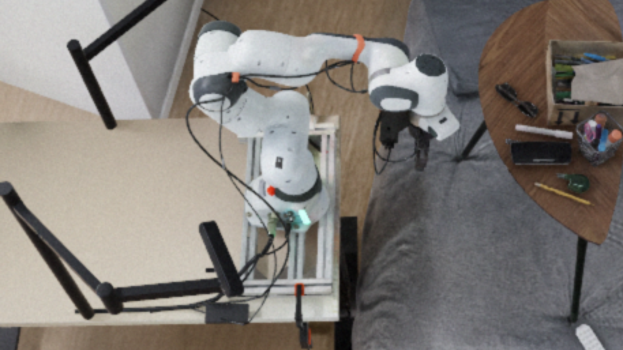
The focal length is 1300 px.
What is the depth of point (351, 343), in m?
3.936
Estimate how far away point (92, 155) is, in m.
3.641
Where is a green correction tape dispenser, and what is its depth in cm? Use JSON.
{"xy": [577, 180], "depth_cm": 325.3}
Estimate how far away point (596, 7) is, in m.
3.539
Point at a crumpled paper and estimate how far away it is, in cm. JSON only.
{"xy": [590, 83], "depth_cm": 333.5}
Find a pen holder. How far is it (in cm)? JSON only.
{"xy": [607, 155], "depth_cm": 329.7}
